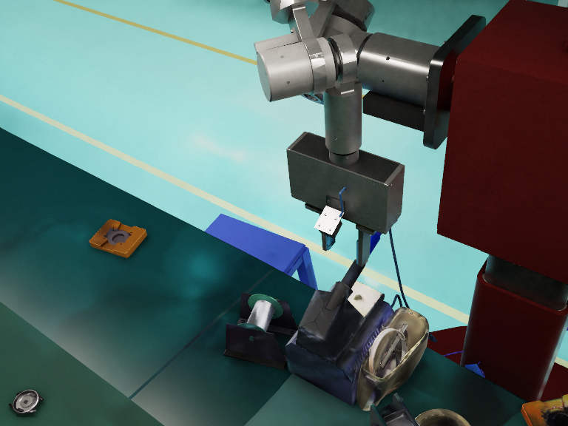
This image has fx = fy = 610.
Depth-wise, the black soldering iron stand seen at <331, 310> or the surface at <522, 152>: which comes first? the surface at <522, 152>
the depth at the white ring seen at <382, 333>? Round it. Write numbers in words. ninety-three centimetres
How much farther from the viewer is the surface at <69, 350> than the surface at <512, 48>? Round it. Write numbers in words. thirty-eight centimetres
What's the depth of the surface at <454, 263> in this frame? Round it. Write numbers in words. two hundred nine centimetres
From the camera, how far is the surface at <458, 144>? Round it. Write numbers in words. seventy-eight centimetres
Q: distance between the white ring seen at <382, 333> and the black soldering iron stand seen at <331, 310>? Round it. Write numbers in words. ten centimetres
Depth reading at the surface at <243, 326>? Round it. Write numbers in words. ninety-nine centimetres
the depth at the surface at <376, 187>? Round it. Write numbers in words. seventy-two centimetres
